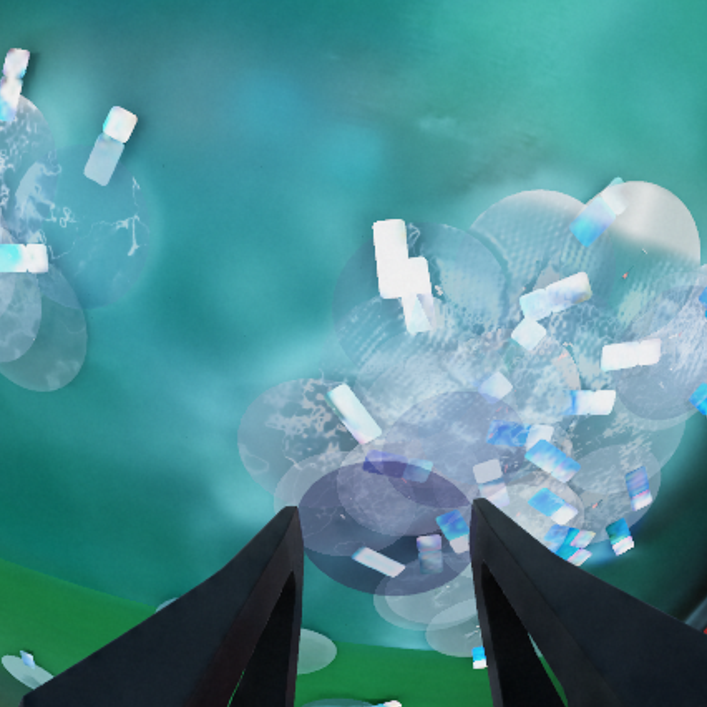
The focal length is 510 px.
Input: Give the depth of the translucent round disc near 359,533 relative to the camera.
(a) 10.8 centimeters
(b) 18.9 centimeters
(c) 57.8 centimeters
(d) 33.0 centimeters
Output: a
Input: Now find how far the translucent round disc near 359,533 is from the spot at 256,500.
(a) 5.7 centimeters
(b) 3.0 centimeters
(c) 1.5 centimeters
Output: a
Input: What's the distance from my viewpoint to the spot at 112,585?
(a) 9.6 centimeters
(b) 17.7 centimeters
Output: b
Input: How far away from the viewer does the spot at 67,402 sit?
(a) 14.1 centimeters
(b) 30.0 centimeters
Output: a
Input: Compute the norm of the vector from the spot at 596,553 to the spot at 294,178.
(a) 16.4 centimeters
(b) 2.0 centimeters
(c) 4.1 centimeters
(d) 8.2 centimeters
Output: a
